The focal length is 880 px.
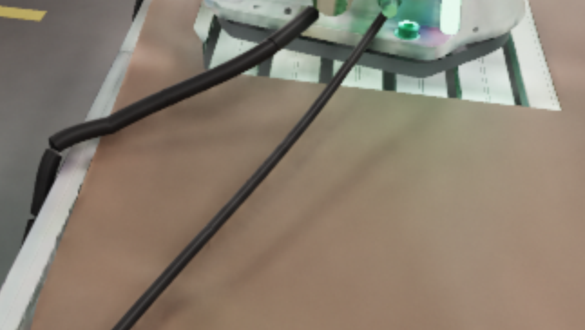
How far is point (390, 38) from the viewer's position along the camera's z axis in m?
0.57

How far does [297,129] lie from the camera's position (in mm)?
476

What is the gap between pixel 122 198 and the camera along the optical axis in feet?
1.51

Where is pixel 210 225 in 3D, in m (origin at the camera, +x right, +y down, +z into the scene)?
(-0.039, 0.028, 0.417)

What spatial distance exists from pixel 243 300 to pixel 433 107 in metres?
0.21

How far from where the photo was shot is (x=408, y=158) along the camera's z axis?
0.52 meters

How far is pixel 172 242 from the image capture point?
0.44 m

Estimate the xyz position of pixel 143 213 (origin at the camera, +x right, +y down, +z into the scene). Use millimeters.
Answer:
(-77, 25, 454)

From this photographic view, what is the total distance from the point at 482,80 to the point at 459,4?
54 mm

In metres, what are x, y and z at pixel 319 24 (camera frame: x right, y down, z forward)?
(0.017, -0.092, 0.581)

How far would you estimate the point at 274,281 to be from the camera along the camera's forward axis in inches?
16.78

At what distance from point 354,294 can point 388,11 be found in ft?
0.59

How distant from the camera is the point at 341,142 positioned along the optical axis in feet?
1.71

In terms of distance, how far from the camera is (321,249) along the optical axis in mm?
448

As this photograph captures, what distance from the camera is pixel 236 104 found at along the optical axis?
54.3cm

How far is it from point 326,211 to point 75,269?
0.443 feet
